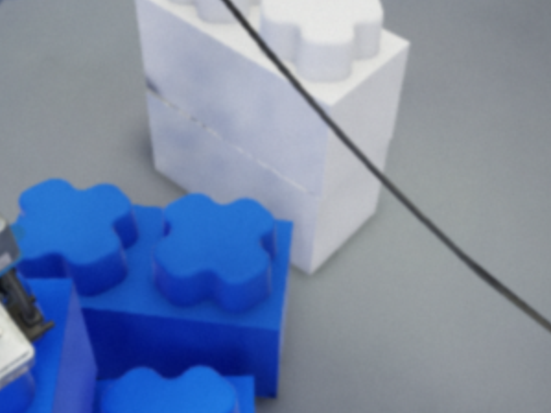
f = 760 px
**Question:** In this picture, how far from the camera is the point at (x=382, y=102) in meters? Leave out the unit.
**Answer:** 0.893

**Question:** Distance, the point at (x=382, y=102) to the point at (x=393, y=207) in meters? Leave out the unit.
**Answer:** 0.245

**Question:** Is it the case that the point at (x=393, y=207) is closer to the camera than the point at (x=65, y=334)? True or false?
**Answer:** False.

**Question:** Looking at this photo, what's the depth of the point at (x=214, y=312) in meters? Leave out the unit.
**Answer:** 0.789

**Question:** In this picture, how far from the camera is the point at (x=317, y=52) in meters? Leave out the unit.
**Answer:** 0.787

